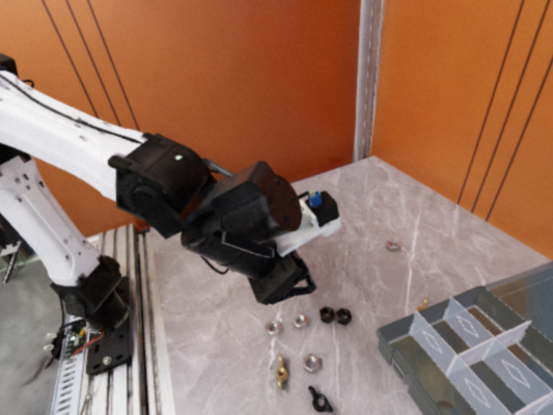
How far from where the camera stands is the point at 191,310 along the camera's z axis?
0.560 meters

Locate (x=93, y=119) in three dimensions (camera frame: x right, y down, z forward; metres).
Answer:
(-0.185, -0.089, 0.296)

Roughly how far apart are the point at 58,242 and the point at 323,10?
2.405 ft

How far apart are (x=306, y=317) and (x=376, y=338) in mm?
113

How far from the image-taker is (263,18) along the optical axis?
67.2cm

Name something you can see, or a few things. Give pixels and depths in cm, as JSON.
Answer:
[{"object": "black wing nut", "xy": [312, 391], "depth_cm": 41.3}]

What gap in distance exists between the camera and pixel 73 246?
1.391 feet

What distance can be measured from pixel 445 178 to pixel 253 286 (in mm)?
596

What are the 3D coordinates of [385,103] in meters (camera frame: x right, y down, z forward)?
(0.300, -0.288, 0.846)

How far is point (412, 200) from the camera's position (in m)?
0.762

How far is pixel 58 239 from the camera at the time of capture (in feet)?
1.329

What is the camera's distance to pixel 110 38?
58.6 centimetres

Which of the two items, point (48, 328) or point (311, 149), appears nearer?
point (48, 328)

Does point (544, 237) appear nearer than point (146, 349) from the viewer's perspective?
No

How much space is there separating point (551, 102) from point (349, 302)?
0.466 m

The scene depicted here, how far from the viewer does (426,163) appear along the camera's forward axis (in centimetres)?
78.1

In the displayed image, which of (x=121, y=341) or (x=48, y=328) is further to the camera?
(x=48, y=328)

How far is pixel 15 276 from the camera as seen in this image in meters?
0.685
